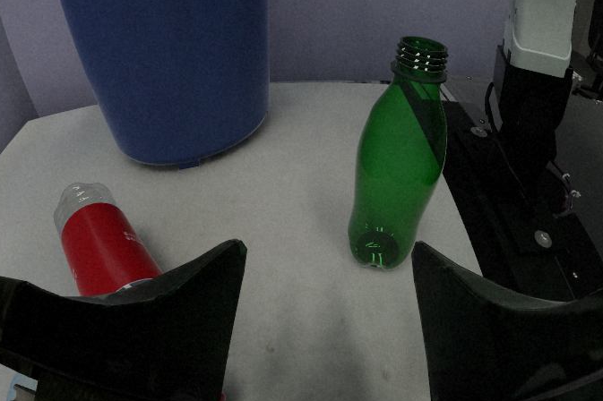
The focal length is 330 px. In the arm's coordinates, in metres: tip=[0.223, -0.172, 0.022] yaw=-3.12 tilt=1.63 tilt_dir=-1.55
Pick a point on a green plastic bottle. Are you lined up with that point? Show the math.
Green plastic bottle: pixel (396, 200)
Where the gripper would land, going straight down: (318, 328)
Error right in the image ≈ 0.044 m
Error up in the image ≈ 0.046 m
Image right, in the arm's axes = (cos(yaw), sin(yaw)) = (cos(-3.12), sin(-3.12)) = (-1.000, -0.022)
Image up, in the arm's axes = (-sin(yaw), cos(yaw)) = (0.022, -1.000)
Move = error right * image right + error up * image up = 0.044 * (-1.000, -0.022) + 0.046 * (0.022, -1.000) = (-0.043, -0.047) m
Goal = tip + move = (0.223, -0.172) + (-0.043, -0.047) = (0.180, -0.219) m
Distance to move = sqrt((-0.043)^2 + (-0.047)^2) = 0.064 m
Lined up (within 0.02 m)? 0.064 >= 0.02, so no
